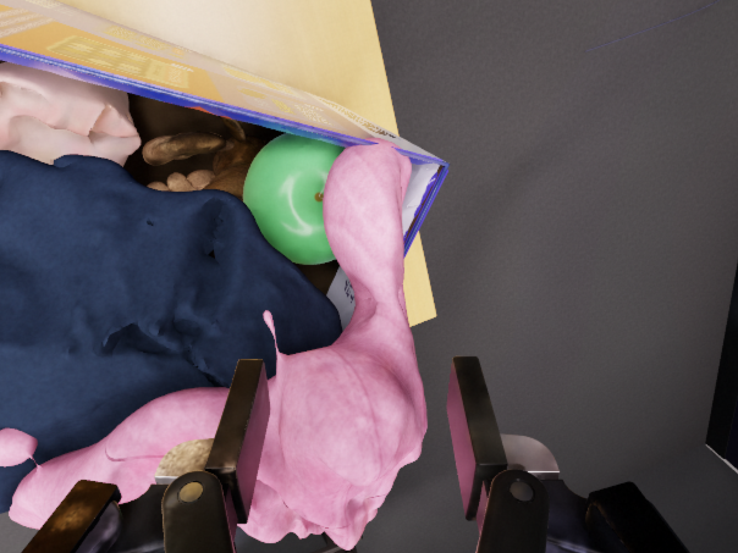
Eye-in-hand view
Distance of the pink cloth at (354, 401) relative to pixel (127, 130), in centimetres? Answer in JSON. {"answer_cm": 23}
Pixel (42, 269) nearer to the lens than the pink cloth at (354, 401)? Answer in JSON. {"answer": false}
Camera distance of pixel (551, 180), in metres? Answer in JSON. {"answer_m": 1.49}
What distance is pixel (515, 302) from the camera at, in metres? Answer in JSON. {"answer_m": 1.67}
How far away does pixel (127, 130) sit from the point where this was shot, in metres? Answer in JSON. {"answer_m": 0.31}
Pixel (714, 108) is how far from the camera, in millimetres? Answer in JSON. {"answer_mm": 1533}
